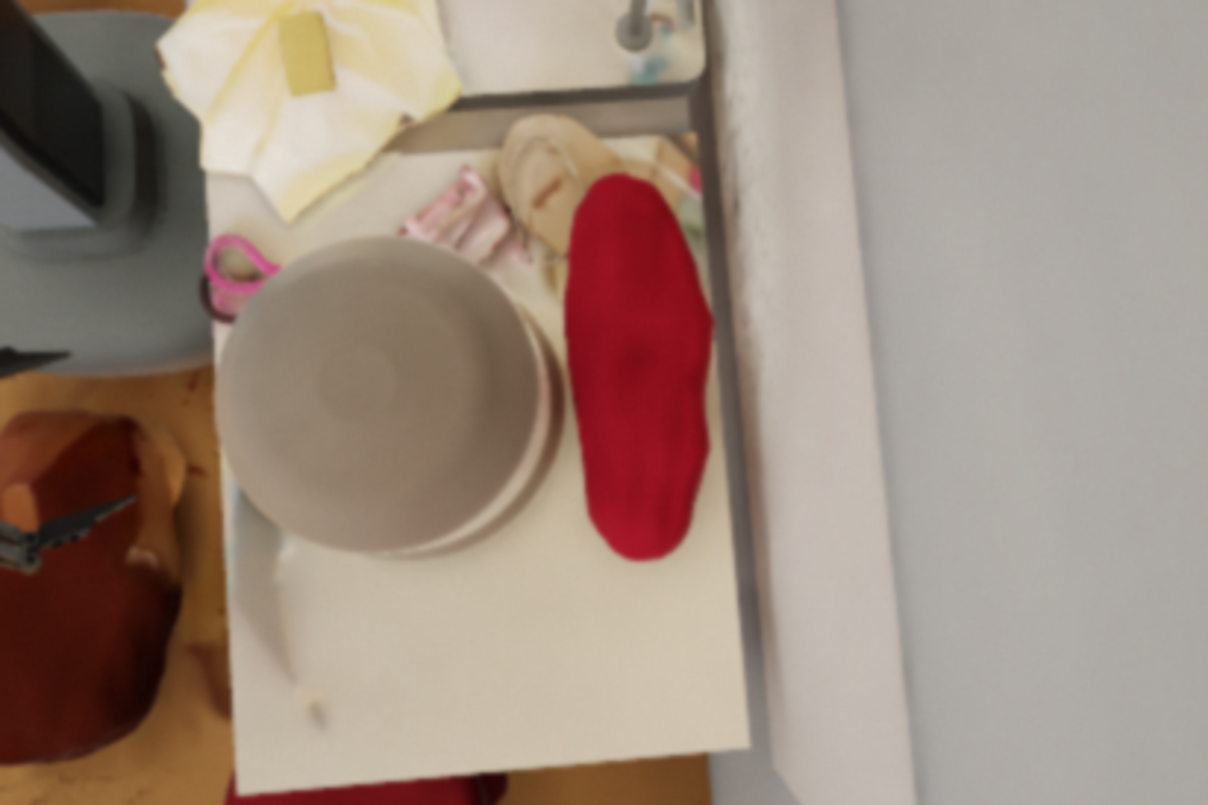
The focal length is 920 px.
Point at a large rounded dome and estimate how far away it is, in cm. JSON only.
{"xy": [315, 380], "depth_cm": 67.0}
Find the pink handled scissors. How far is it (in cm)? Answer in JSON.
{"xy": [242, 286], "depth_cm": 92.3}
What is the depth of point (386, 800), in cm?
136.3
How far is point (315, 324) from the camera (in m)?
0.676
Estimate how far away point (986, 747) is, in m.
0.477
